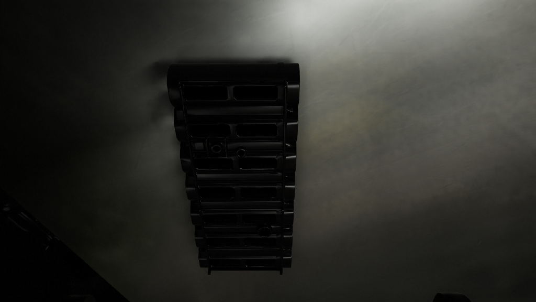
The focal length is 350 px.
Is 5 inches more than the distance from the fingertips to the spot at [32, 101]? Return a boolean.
false

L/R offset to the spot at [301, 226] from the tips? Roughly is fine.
1 inch to the right

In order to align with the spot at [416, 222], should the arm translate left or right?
right

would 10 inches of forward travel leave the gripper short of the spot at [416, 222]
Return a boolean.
false

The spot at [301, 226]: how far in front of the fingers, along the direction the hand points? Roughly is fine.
approximately 5 inches

